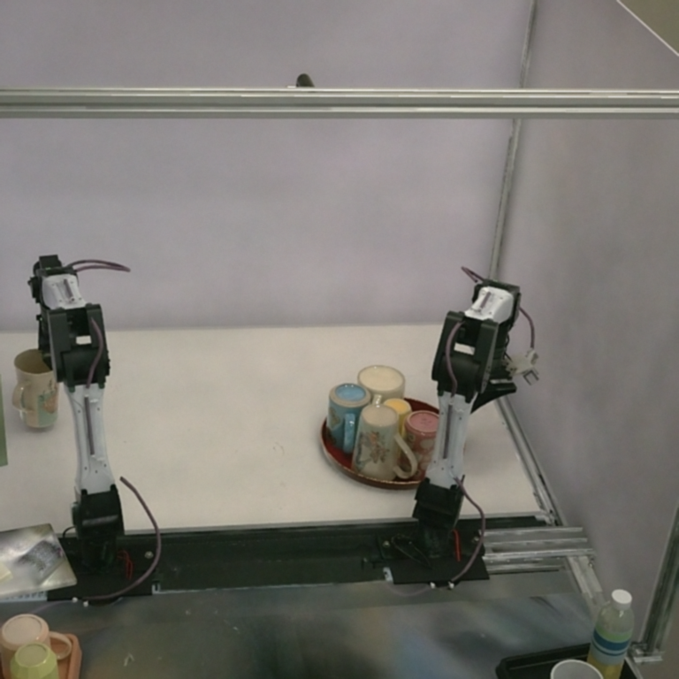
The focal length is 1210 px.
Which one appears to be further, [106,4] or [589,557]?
[106,4]

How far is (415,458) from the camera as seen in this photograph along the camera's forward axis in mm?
2398

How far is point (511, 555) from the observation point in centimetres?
227.4

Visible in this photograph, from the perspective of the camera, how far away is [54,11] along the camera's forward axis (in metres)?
2.445

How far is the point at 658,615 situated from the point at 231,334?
1238mm

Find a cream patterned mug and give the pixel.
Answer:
(374, 450)

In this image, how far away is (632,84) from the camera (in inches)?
81.85

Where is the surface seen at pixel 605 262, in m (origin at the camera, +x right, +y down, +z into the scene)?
(0.486, -0.142, 2.220)

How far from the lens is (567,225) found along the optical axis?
2.414 metres

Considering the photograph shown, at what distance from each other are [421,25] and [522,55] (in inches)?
9.24

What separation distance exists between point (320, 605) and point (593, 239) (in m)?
0.842

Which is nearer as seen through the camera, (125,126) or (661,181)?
(661,181)

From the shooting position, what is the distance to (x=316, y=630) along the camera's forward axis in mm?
2083

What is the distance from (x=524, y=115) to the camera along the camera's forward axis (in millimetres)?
1510

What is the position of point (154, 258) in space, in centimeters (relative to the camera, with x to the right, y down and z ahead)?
(-42.4, -18.5, 277.6)

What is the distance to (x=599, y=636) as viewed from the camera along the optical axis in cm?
195.0

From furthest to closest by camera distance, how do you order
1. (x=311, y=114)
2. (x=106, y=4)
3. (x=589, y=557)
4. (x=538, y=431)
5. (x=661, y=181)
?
(x=538, y=431)
(x=106, y=4)
(x=589, y=557)
(x=661, y=181)
(x=311, y=114)

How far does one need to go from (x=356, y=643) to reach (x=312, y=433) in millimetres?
593
